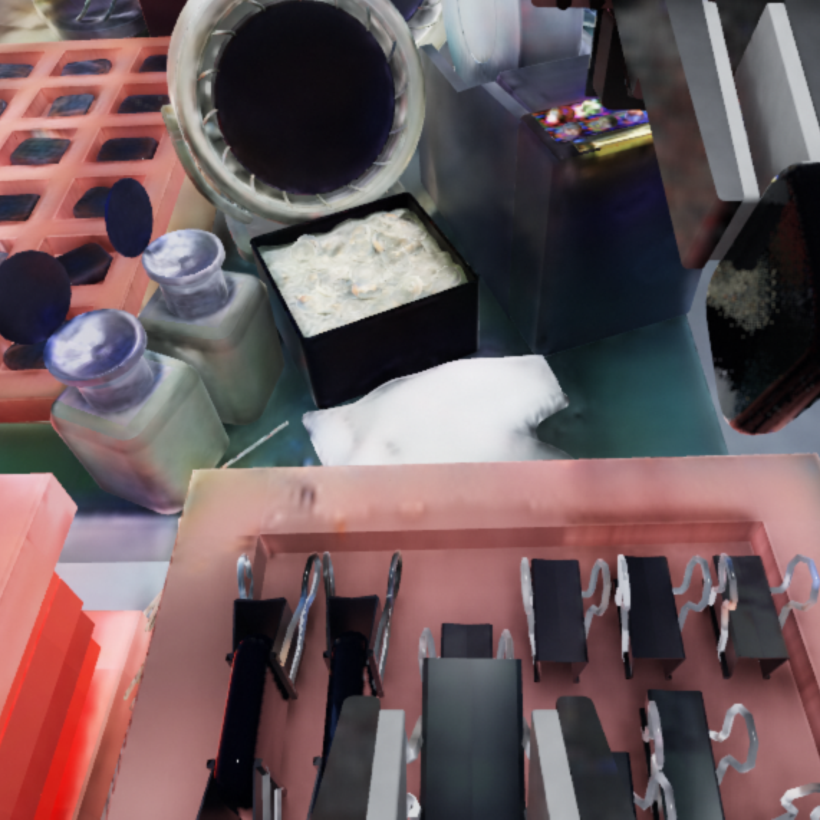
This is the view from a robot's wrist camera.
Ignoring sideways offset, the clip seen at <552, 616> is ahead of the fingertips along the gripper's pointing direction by 11.4 centimeters.
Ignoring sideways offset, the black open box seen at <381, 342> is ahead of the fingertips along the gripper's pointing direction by 30.4 centimeters.
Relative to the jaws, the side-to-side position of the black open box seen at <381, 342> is 3.6 centimeters left.
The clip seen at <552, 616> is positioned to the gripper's right.
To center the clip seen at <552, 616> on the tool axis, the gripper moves 2.9 centimeters right and 5.5 centimeters down.
